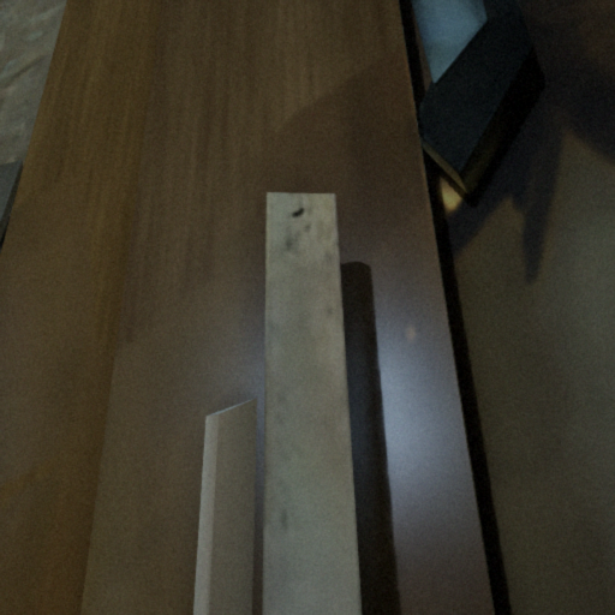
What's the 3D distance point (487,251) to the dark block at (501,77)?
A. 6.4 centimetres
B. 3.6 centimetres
A
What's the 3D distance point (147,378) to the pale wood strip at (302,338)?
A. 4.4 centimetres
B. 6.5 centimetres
B
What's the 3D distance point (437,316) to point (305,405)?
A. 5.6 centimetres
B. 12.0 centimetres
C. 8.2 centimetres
A
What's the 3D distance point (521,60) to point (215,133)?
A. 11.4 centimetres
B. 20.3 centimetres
A
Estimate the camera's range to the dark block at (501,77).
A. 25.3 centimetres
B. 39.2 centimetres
A
